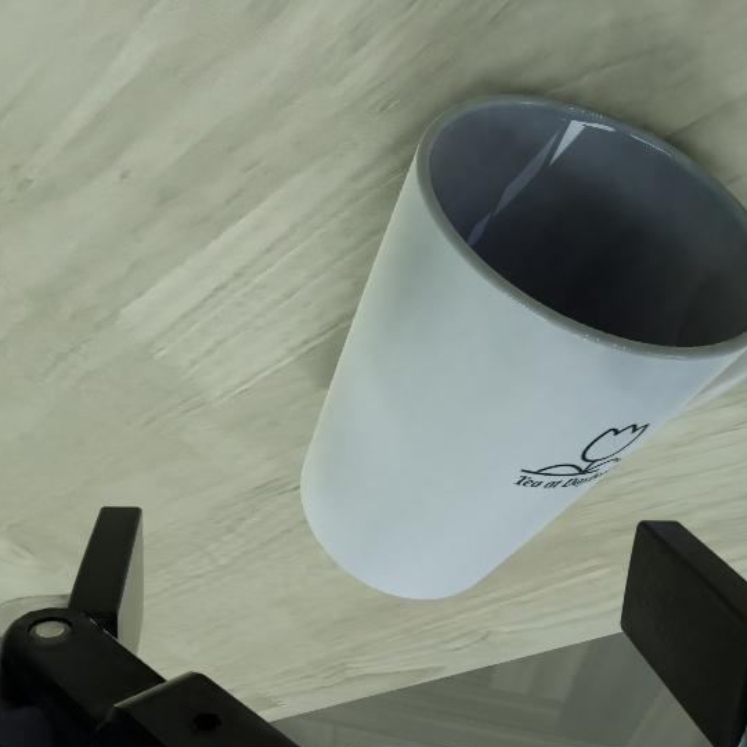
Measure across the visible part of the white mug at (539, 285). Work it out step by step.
Real size ≈ 13.1 cm
Edge pixels: (303, 466), (699, 165)
Apparent size = √((699 − 303)² + (466 − 165)²) = 497 px
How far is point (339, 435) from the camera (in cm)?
24.6
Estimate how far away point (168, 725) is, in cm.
8.6
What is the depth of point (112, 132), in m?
0.26
